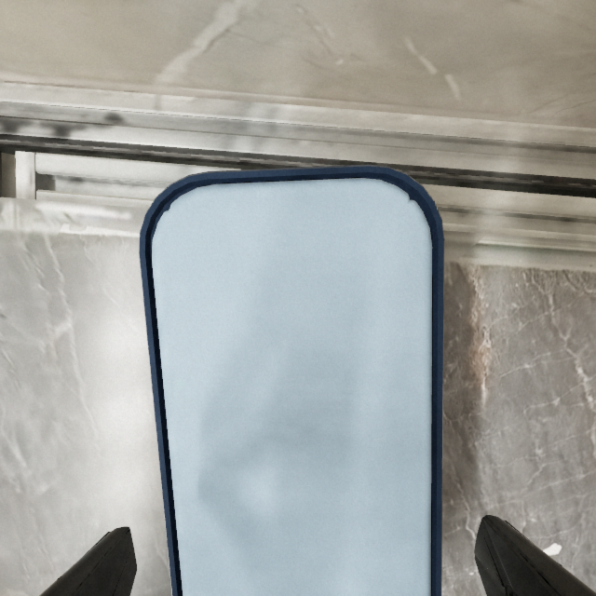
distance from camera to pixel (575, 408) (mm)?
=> 172 mm
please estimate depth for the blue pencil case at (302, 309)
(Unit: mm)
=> 106 mm
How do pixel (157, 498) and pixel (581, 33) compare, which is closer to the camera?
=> Pixel (581, 33)
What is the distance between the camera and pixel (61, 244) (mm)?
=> 162 mm
